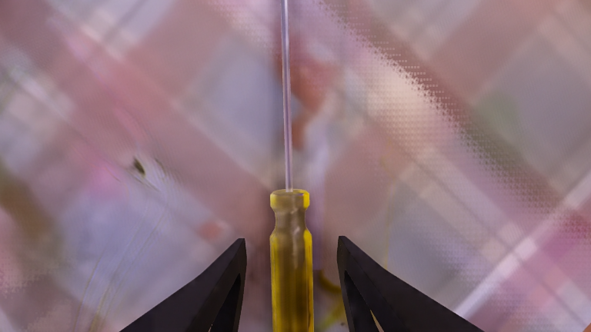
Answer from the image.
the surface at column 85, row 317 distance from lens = 12 centimetres
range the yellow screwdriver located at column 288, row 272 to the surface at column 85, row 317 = 11 centimetres
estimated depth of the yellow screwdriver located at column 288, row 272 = 11 centimetres
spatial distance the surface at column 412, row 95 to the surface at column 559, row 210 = 11 centimetres
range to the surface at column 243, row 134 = 12 centimetres
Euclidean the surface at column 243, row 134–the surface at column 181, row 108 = 3 centimetres
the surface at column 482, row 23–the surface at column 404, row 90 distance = 5 centimetres
